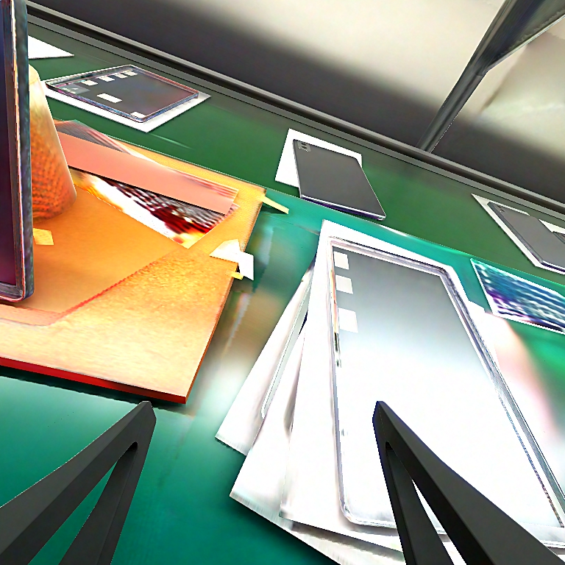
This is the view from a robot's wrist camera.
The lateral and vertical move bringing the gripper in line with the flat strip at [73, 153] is 9in left and 4in up.
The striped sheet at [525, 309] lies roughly 18in from the fingertips.
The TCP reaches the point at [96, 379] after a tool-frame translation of 4in left, 1in down and 2in forward.
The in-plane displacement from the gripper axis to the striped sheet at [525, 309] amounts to 14in right and 4in down.
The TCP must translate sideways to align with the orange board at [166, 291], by 3in left.
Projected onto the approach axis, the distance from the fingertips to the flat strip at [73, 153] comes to 10in.
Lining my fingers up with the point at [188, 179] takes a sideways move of 4in left.
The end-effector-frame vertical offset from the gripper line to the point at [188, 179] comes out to 3in up.
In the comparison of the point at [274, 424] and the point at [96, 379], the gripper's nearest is the point at [274, 424].
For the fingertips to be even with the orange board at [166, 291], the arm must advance 4in.
